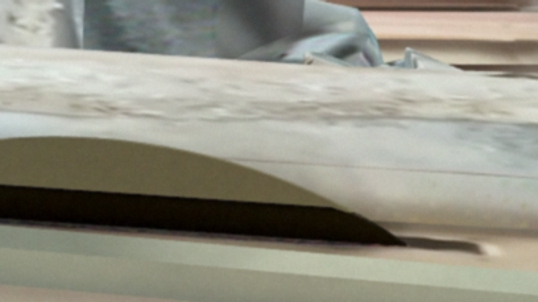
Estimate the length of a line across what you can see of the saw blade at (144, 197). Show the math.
Actual size ~ 2.2 cm
Endpoints: (142, 228), (148, 143)
Size in pixels = sqrt((148 - 142)**2 + (228 - 143)**2) = 85 px
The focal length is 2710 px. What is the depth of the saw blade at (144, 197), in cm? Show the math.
Distance = focal length * actual size / size in pixels = 2710 * 2.2 / 85 = 70.1 cm
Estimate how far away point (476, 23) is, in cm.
127.3
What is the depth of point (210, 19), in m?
0.819
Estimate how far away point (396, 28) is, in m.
1.258
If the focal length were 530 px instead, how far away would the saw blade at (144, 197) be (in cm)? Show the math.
Distance = focal length * actual size / size in pixels = 530 * 2.2 / 85 = 13.7 cm
